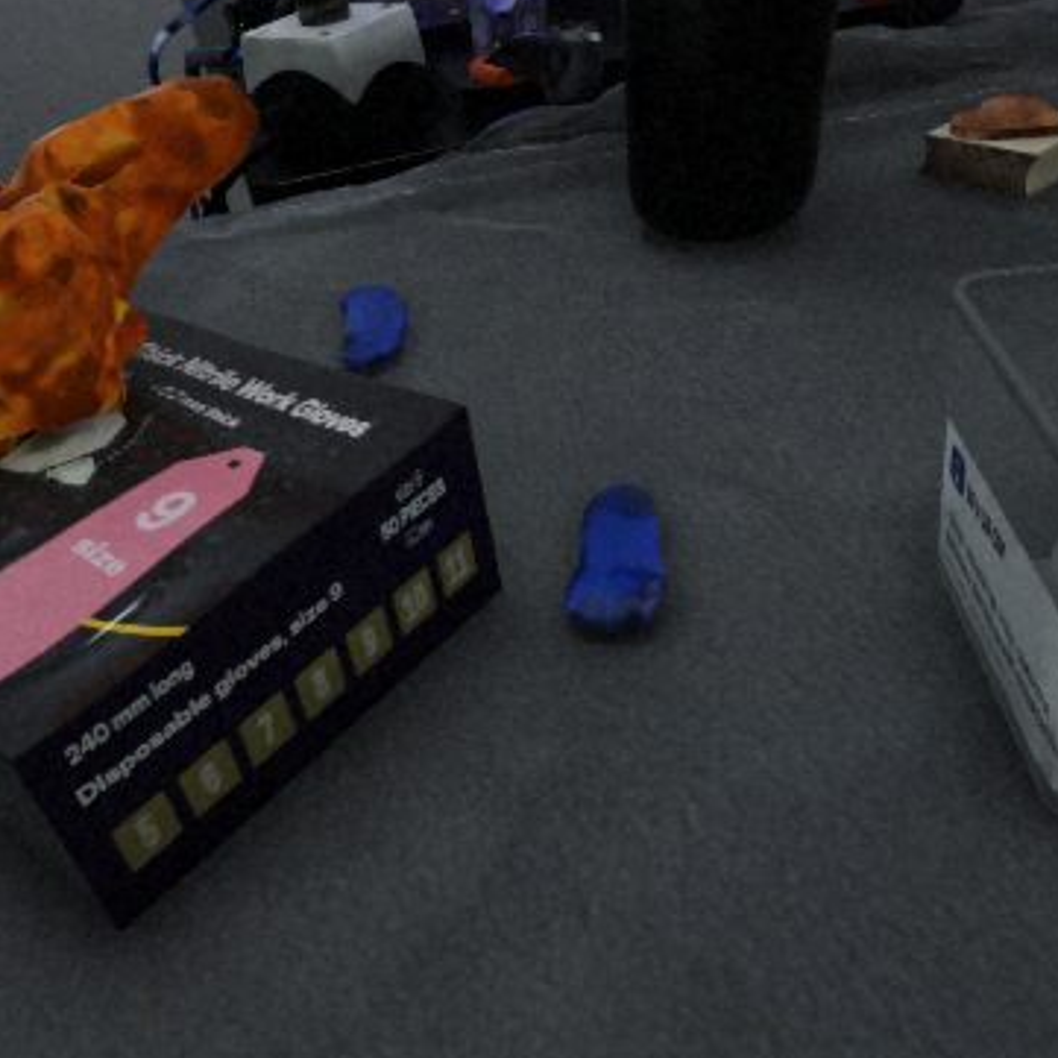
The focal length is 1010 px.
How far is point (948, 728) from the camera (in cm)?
22.6
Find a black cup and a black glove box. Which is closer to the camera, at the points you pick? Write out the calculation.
Black cup: pixel (690, 124), depth ≈ 39.2 cm
Black glove box: pixel (177, 681), depth ≈ 20.0 cm
Compare the depths: 20.0 < 39.2
Closer to the camera: black glove box
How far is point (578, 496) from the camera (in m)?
0.31
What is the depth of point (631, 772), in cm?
22.8
